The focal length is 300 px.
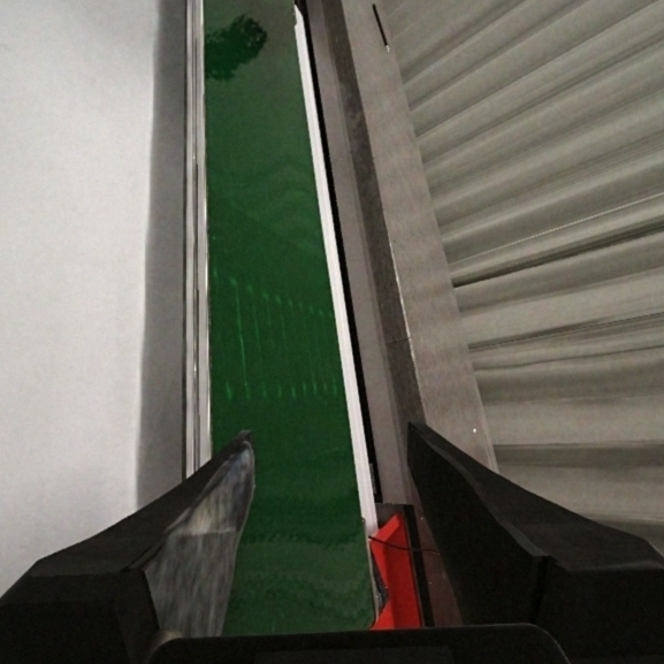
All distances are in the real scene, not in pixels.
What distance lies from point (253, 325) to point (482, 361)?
868 mm

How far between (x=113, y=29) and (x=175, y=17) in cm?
10.5

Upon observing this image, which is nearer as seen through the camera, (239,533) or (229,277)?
(239,533)

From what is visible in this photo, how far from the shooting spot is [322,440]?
0.24 metres

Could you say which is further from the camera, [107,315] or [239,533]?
[107,315]

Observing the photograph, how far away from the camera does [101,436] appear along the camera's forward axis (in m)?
0.17

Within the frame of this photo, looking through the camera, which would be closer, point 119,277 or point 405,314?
point 119,277

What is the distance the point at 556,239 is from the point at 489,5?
0.98 m

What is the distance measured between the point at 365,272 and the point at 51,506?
1.406ft

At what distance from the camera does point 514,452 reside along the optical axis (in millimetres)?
845

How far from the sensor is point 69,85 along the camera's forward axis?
0.20 m

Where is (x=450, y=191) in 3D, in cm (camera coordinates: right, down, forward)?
(42.1, -50.4, 106.8)

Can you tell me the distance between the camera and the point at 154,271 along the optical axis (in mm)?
221

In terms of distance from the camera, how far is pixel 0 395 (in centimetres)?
14.1

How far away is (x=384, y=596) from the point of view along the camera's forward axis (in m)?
0.25

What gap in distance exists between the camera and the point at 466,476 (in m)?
0.07

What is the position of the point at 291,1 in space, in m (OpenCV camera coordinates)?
(-0.058, -0.465, 0.408)
